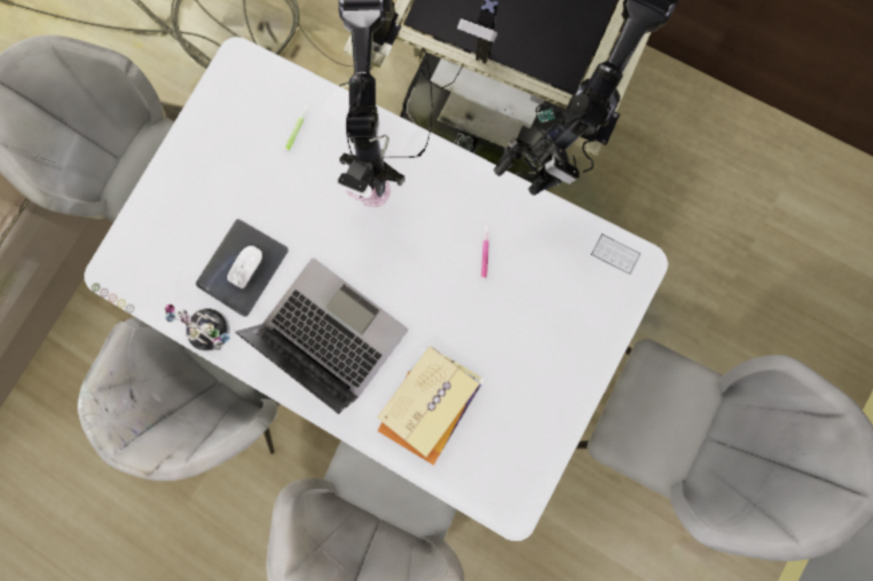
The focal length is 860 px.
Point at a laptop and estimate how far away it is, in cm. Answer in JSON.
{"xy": [308, 326], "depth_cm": 208.8}
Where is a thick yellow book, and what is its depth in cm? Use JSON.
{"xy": [420, 426], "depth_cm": 196.0}
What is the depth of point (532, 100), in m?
2.564
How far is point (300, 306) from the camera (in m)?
2.100
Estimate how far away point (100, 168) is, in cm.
250.8
